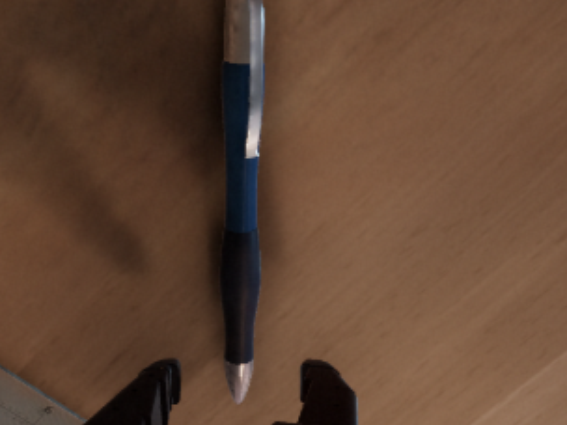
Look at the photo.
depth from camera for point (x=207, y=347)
24.2cm
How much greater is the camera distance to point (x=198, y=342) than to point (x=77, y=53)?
4.3cm
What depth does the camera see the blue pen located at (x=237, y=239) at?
21.4cm
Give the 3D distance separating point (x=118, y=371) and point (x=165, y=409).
4.9cm
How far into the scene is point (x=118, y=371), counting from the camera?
24.2cm
